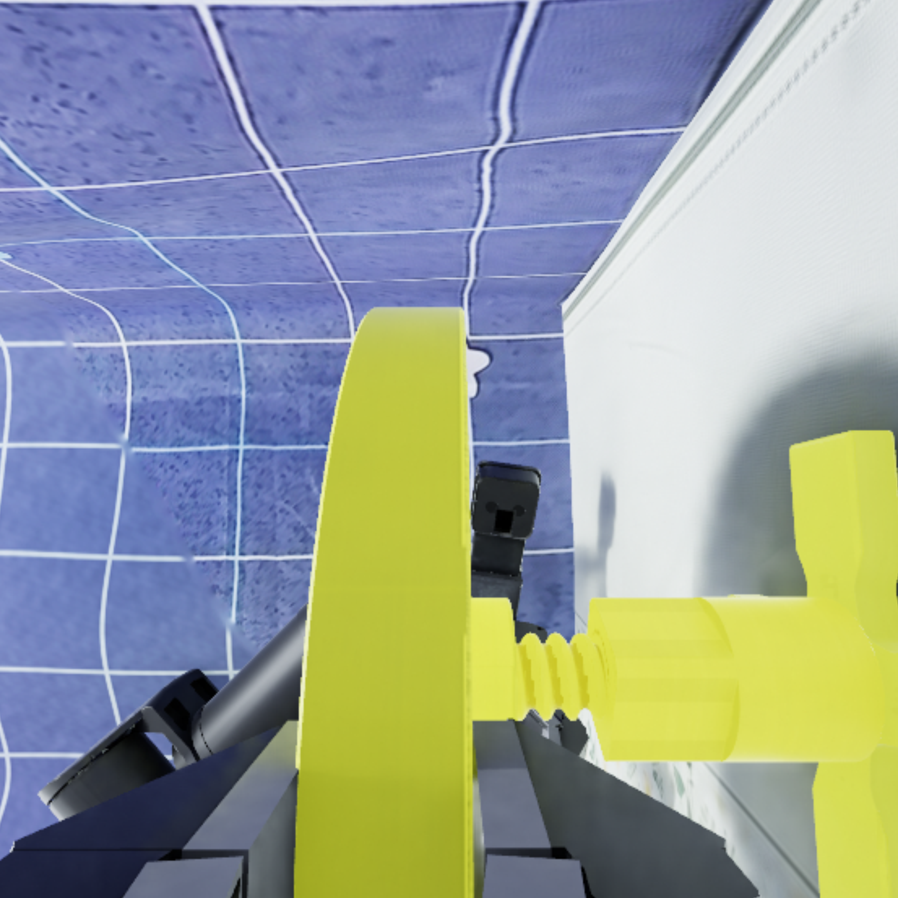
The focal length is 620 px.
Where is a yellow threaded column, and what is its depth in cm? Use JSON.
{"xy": [664, 656], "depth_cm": 15.0}
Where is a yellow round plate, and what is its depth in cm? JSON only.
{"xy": [382, 528], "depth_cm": 8.5}
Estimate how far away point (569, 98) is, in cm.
26.4
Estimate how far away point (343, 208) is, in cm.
37.7
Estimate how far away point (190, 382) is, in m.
0.617
